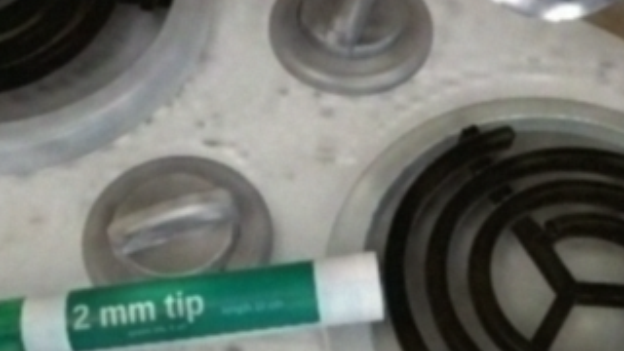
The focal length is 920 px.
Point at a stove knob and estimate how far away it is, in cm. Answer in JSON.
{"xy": [174, 240], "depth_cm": 25.3}
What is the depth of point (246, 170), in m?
0.28
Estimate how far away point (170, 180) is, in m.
0.26
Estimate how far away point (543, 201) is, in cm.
25.6
